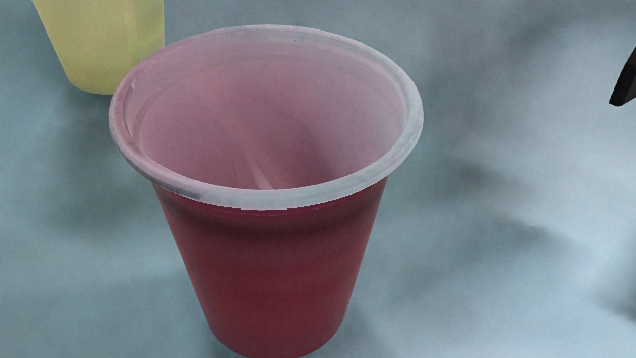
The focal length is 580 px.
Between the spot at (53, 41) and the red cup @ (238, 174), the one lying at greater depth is the spot at (53, 41).
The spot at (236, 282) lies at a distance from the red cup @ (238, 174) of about 5.3 cm.
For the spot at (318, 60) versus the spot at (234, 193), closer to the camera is the spot at (234, 193).
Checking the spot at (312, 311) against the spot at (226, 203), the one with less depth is the spot at (226, 203).
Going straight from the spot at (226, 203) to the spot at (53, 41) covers 19.7 cm.
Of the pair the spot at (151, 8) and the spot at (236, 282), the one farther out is the spot at (151, 8).
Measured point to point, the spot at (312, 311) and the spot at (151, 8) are 17.3 cm apart.
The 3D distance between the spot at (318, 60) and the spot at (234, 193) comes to 6.9 cm.
